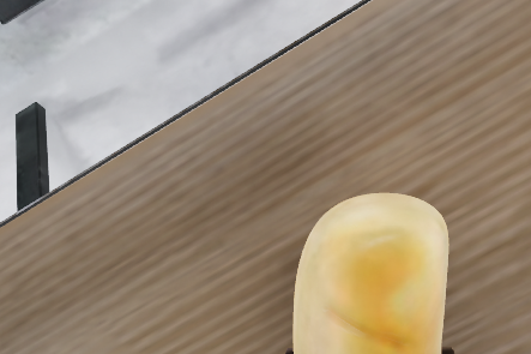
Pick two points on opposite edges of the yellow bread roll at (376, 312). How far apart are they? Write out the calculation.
Physical size ~ 3.1 cm
Opposite edges: (293, 312), (444, 312)
Size in pixels = 444 - 293 = 151 px
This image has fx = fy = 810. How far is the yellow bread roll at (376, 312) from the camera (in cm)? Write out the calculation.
Depth = focal length * physical size / size in pixels = 810 * 3.1 / 151 = 16.6 cm
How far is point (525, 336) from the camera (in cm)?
23.6
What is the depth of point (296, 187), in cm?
22.2
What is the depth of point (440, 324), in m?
0.173
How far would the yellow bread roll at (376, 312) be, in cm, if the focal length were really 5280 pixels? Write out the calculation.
Depth = focal length * physical size / size in pixels = 5280 * 3.1 / 151 = 108.4 cm
